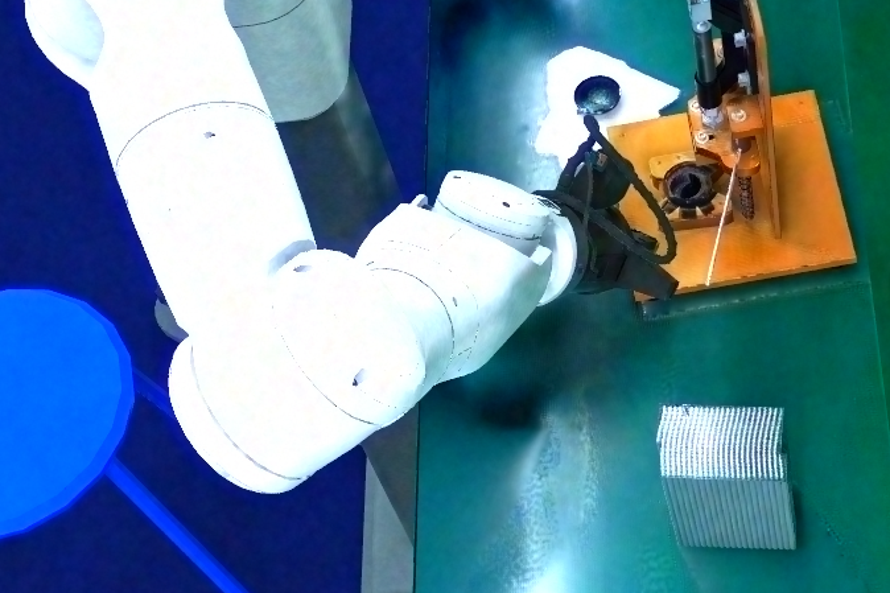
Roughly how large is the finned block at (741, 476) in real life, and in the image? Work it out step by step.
Real size: about 9.6 cm
Opposite edges: (658, 476), (792, 476)
Apparent size = 792 - 658 = 134 px
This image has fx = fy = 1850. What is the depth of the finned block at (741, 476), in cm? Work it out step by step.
Depth = focal length * real size / apparent size = 1850 * 9.6 / 134 = 132.5 cm
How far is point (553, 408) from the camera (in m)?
1.510
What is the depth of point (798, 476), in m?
1.449
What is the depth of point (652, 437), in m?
1.484
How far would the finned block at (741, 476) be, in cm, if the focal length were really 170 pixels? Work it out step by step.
Depth = focal length * real size / apparent size = 170 * 9.6 / 134 = 12.2 cm
